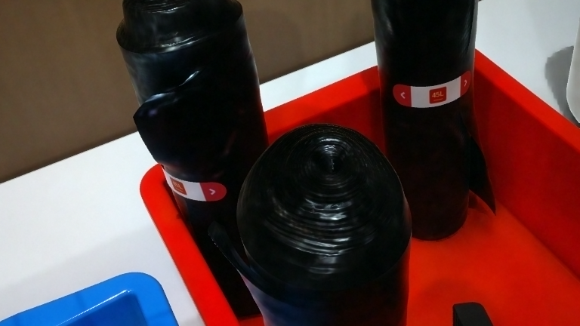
[INFO] pixel <481, 207> range from camera: 330 mm.
[INFO] pixel <485, 321> depth: 163 mm.
[INFO] closer to camera (pixel <343, 32> vs pixel <4, 202>): Pixel <4, 202>.
[INFO] est. distance pixel <343, 32> to pixel <122, 145>: 168 mm.
[INFO] far object pixel <122, 145> vs pixel <204, 290>: Pixel <122, 145>.
